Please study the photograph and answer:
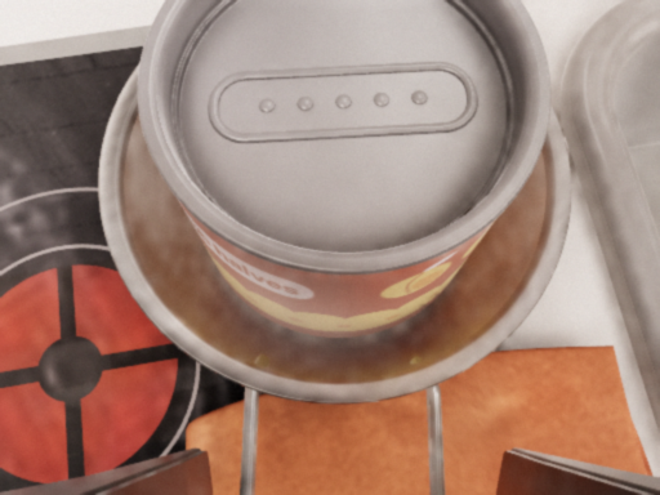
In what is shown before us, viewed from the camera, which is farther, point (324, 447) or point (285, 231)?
point (324, 447)

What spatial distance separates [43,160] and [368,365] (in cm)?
10.0

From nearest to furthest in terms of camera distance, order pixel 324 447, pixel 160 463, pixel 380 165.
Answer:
pixel 160 463
pixel 380 165
pixel 324 447

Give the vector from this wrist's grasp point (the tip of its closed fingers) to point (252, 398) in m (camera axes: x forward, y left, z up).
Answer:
(0.005, 0.019, 0.011)

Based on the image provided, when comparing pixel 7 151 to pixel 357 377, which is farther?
pixel 7 151

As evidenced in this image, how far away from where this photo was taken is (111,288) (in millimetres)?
159

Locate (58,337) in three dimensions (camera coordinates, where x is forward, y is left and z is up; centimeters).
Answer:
(15.6, 6.4, -2.1)

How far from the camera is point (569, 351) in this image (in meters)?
0.15

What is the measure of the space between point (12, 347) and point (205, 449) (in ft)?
0.18

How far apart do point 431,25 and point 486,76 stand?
1.4 cm

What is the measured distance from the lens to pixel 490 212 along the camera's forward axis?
9.7cm

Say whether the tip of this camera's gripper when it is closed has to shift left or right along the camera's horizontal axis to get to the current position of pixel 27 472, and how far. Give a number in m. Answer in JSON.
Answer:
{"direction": "left", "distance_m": 0.072}

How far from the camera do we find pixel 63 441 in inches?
5.84

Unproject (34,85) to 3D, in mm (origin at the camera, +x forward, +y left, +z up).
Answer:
(177, 79, 43)

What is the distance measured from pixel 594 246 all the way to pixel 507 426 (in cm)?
5.3

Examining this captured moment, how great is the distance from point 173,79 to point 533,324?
10.2 cm

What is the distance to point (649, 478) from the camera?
0.07 m

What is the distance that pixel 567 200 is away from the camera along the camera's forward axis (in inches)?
5.24

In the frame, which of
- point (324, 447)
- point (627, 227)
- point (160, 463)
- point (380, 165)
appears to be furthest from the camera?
point (627, 227)

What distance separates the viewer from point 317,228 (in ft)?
0.34

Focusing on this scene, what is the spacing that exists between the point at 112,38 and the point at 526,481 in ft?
0.50

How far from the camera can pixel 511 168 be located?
0.10 metres

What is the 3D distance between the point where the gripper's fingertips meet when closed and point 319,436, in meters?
0.03

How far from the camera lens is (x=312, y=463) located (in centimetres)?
14.0

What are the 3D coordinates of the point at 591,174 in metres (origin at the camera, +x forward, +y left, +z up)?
(0.168, -0.067, 0.019)

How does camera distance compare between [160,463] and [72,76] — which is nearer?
[160,463]

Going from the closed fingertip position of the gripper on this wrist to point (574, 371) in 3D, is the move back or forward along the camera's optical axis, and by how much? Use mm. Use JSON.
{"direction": "forward", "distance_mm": 34}
